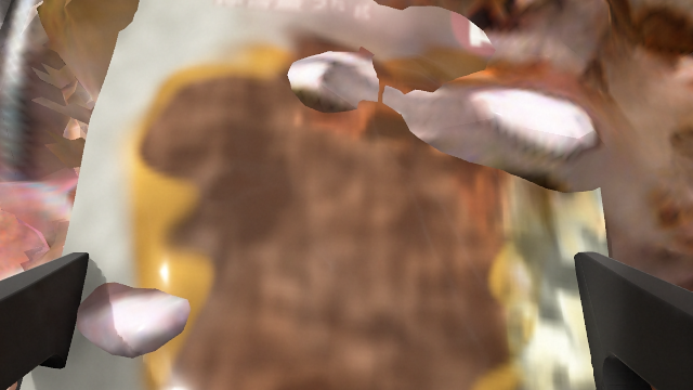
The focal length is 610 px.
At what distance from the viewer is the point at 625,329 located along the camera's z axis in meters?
0.069

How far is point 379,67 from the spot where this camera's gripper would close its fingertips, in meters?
0.034

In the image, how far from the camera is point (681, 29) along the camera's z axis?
116 mm

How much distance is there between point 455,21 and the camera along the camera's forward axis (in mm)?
101

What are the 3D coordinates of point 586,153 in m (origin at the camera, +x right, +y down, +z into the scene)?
(0.033, -0.006, 0.084)

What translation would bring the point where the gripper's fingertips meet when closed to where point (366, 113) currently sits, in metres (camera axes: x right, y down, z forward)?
(0.005, -0.026, 0.000)

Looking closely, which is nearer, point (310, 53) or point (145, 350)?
point (145, 350)

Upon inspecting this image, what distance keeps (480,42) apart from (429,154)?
0.025 m

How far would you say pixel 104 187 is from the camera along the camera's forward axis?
0.085 m

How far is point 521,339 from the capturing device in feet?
0.255

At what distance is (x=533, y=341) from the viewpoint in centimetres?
7.8

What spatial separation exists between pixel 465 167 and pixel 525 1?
28 millimetres

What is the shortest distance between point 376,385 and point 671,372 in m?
0.032

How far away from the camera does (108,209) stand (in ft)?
0.276

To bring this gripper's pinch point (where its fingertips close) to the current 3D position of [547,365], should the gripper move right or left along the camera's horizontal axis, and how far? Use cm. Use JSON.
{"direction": "right", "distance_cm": 2.7}

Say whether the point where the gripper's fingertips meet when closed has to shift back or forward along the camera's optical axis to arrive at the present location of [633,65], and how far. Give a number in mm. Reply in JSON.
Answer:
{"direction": "forward", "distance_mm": 24}

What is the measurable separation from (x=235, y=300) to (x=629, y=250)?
6.4 centimetres

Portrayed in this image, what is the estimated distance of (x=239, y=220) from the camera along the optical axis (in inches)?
3.23

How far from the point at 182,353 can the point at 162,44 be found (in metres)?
0.049

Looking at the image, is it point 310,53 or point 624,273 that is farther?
point 310,53

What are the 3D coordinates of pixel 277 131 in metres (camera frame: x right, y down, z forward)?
(-0.010, -0.009, 0.087)

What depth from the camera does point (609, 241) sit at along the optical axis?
0.325ft

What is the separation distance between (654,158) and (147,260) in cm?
8.1

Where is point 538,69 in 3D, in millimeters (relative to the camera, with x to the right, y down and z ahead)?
(29, -19, 92)
